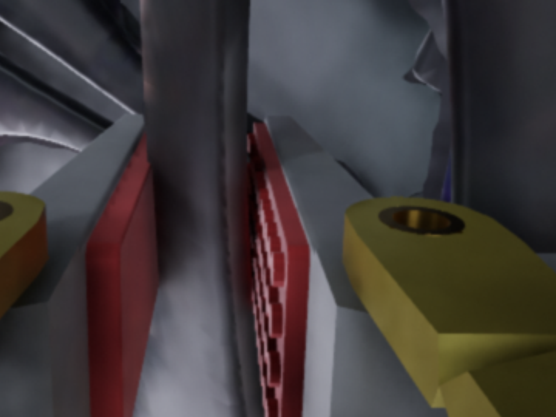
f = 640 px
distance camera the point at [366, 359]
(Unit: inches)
1.8 inches

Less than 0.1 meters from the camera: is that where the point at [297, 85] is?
no

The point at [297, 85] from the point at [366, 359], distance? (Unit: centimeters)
17.8 centimeters

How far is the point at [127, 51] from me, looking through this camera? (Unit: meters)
0.194 meters

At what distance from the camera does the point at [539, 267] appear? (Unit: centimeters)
4.1 centimeters

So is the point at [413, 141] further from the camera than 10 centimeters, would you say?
yes

